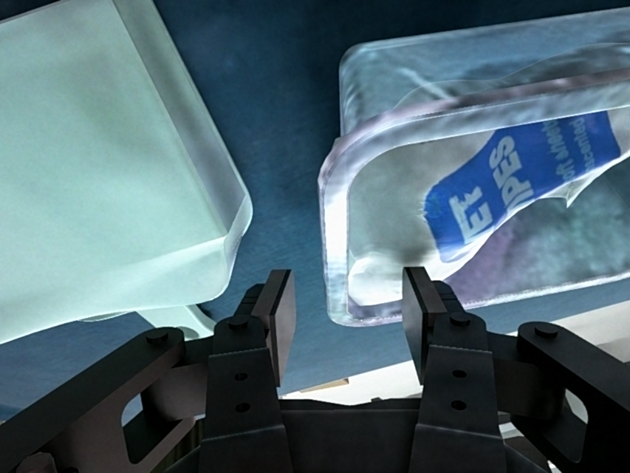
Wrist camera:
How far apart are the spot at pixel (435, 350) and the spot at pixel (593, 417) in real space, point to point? 32 mm.
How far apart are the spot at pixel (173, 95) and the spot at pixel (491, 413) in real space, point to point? 114 mm.
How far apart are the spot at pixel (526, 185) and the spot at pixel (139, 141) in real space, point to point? 122 mm.
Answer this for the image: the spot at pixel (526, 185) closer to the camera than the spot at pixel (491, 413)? No.
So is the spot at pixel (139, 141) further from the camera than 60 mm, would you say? Yes.
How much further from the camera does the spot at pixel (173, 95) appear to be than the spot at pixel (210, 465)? 72 mm.
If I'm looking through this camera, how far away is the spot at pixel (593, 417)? 85 mm.
